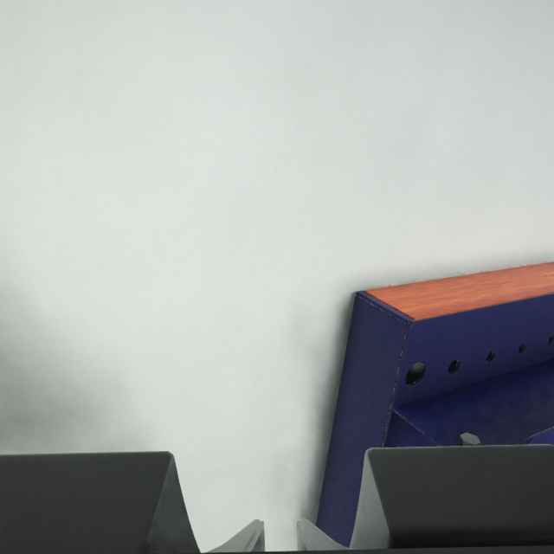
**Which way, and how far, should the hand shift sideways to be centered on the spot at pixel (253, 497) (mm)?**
left by 11 millimetres

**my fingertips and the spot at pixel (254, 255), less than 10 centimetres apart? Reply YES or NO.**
YES

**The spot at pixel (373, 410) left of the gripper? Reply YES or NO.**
NO

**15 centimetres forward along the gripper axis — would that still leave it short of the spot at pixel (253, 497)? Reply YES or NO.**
NO

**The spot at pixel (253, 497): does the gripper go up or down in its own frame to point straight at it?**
down

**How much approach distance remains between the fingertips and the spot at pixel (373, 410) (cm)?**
7 centimetres

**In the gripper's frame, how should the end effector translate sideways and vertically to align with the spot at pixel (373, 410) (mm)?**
right by 36 millimetres, down by 17 millimetres

